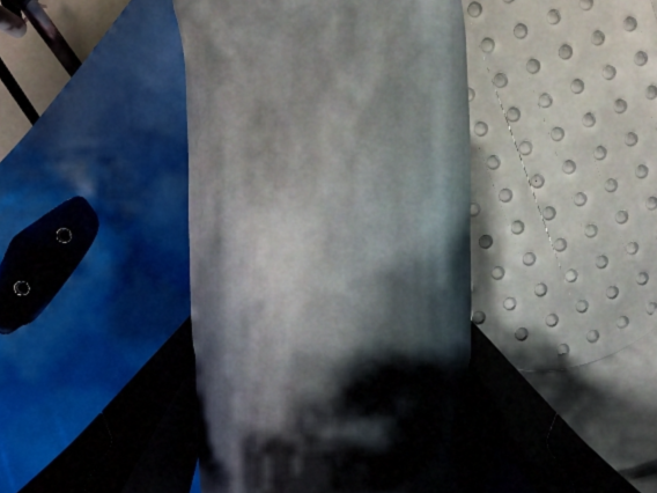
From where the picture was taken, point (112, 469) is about 8 centimeters away.
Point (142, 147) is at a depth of 23 centimeters.
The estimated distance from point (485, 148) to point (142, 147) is 15 centimeters.
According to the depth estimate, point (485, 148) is 24 centimeters from the camera.
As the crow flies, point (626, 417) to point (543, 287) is 7 centimeters.
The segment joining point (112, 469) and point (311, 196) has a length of 5 centimeters.
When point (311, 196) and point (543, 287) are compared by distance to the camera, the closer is point (311, 196).
